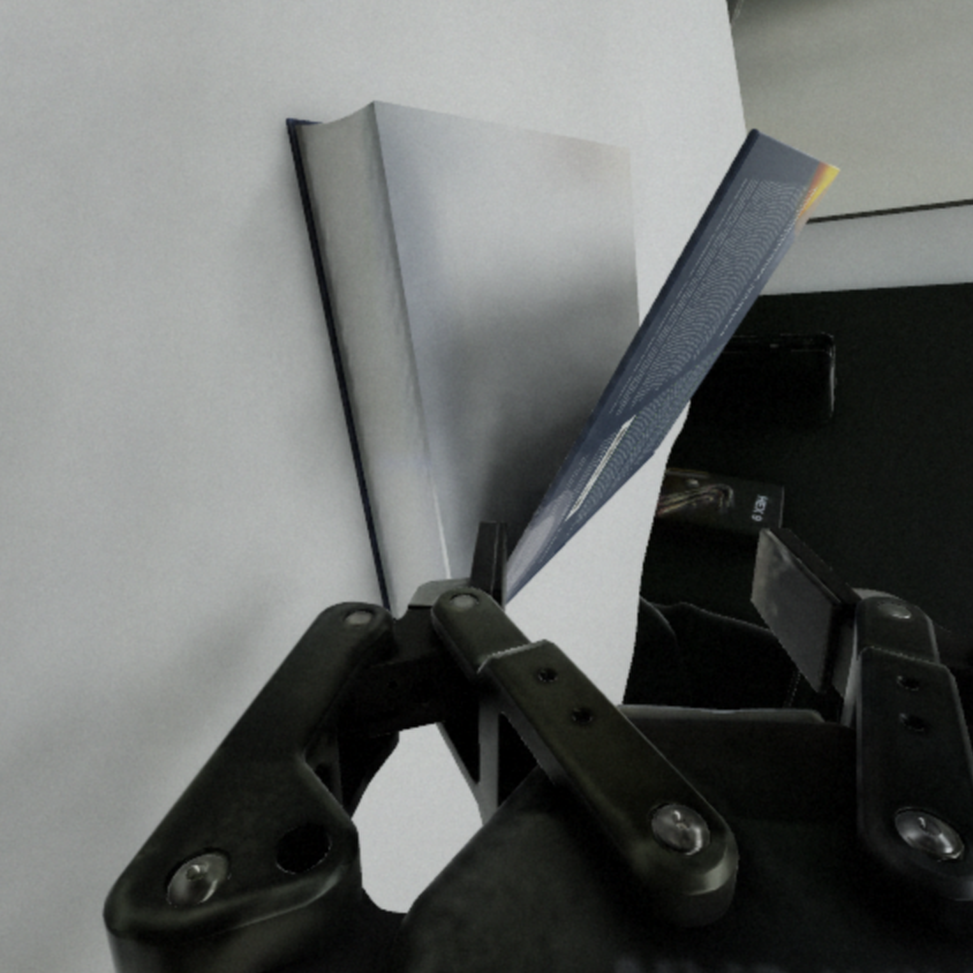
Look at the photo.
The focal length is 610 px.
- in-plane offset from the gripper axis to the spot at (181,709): 13.6 cm to the left, then 6.2 cm down
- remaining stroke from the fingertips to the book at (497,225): 11.8 cm
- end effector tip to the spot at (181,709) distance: 14.9 cm
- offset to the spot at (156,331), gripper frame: 13.7 cm to the left, then 5.5 cm up, then 2.8 cm forward
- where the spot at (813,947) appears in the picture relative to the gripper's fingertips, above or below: below
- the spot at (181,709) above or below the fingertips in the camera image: below
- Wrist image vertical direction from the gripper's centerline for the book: up
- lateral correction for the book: 3.9 cm to the left
